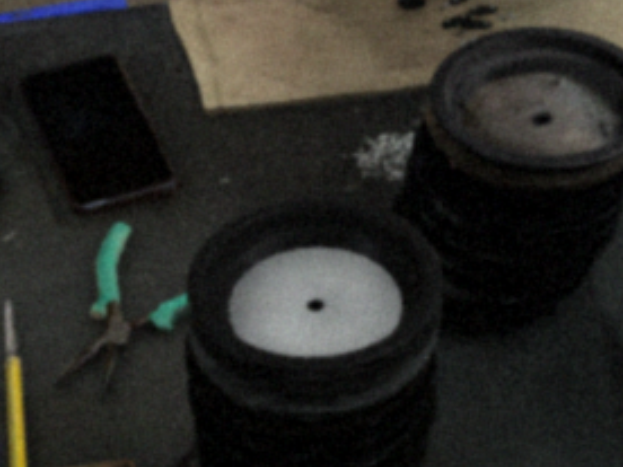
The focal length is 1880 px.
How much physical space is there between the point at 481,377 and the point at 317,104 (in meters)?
0.30

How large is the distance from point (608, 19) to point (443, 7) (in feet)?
0.42

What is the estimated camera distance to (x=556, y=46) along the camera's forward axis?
1.20 m

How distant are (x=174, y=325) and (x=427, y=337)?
0.860 ft

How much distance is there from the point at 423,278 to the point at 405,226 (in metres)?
0.04

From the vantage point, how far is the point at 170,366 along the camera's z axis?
120.2 centimetres

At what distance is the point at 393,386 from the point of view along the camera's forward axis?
3.319ft

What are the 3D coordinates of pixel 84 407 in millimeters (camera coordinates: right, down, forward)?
(-142, 109, 1178)

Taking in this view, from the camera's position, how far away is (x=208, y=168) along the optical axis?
1351 mm

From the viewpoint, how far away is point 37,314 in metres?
1.24

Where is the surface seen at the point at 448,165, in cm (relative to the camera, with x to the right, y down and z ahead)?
(8.3, -4.1, 114.9)

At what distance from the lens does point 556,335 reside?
121.2cm

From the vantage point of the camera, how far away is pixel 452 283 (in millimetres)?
1193

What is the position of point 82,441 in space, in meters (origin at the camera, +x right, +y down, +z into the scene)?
(-0.141, 0.128, 1.156)

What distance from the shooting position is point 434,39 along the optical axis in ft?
4.77

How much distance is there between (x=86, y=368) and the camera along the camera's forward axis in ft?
3.95
